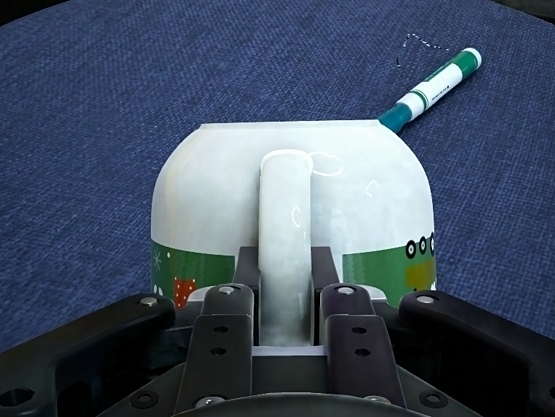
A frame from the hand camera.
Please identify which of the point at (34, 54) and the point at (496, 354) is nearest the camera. point at (496, 354)
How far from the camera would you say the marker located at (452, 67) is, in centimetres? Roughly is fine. 46
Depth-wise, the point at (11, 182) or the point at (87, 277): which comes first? point at (87, 277)
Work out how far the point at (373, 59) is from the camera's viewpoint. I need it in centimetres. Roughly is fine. 50
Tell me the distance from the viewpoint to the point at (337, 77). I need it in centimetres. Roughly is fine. 48
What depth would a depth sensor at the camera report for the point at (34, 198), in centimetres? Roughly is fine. 39
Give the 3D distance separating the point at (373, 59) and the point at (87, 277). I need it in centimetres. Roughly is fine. 28
